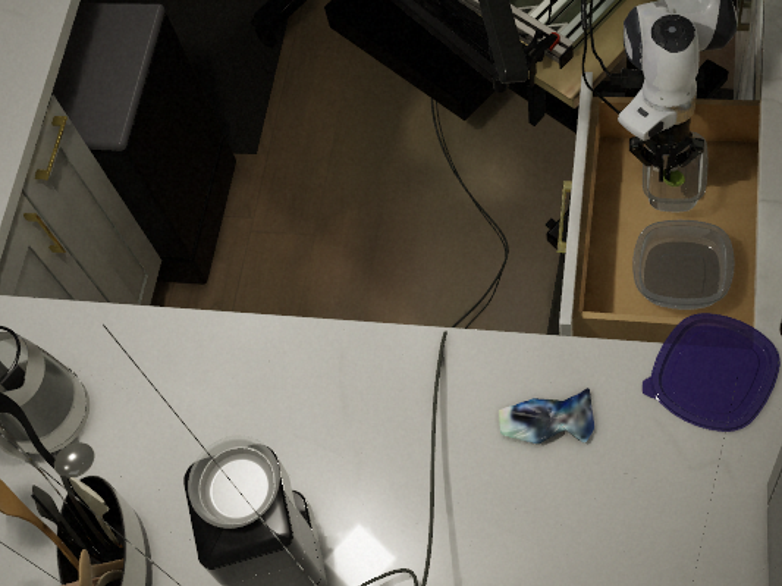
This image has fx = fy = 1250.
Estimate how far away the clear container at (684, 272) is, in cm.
211.2
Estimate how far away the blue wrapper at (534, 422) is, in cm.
192.2
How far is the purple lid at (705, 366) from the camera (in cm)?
186.4
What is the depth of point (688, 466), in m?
1.883
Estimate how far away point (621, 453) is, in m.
1.914
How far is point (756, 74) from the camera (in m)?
2.444
